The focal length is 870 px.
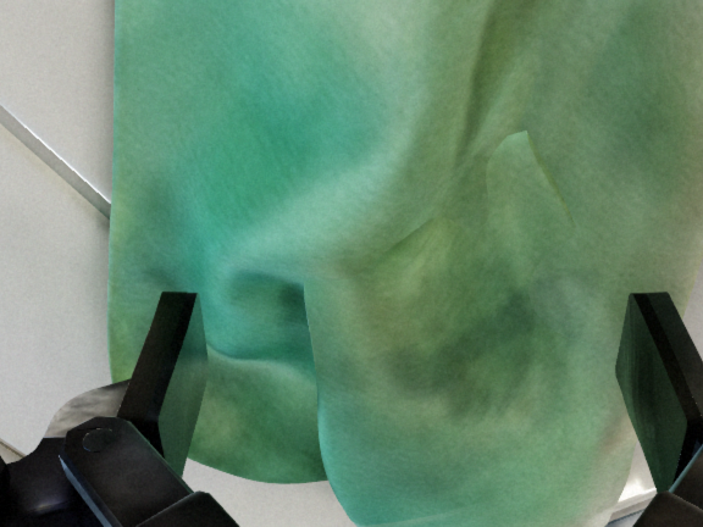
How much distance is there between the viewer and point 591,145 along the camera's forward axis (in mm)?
168

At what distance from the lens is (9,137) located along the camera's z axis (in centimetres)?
17.6

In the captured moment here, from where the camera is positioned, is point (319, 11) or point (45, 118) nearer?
point (319, 11)

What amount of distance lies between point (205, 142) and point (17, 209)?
0.172ft

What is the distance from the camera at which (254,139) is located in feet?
0.51

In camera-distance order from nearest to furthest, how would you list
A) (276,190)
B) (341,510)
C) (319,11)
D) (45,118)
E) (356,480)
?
(319,11), (276,190), (45,118), (356,480), (341,510)

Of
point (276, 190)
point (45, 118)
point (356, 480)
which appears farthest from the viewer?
point (356, 480)

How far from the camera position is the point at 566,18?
15.3cm

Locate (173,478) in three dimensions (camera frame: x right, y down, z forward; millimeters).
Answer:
(-26, 31, 126)

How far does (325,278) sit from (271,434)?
0.07m

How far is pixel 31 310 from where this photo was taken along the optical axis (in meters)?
0.20

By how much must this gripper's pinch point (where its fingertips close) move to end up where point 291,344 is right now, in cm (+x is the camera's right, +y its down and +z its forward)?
(-2.6, 1.2, 1.3)

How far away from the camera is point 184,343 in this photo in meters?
0.16

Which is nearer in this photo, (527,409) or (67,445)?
(67,445)

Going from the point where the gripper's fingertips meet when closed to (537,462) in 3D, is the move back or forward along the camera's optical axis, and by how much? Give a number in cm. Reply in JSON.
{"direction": "forward", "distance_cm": 2.3}

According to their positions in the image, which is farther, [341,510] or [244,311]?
[341,510]

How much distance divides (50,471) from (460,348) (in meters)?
0.08

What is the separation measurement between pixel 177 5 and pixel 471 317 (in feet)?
0.28

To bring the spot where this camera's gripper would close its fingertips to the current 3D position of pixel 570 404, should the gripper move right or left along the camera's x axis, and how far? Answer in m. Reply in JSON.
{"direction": "right", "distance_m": 0.039}

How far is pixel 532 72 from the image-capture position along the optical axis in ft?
0.52

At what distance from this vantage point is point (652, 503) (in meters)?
0.12

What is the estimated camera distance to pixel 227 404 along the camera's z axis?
21.2 cm

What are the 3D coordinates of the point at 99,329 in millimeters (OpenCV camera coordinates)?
(-60, 16, 209)

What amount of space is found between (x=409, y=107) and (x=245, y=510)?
158mm

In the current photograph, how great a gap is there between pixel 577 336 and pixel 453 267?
0.04m

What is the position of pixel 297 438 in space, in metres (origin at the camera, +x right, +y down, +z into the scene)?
(-0.013, 0.043, 0.214)

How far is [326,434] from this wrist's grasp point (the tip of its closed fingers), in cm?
3.6
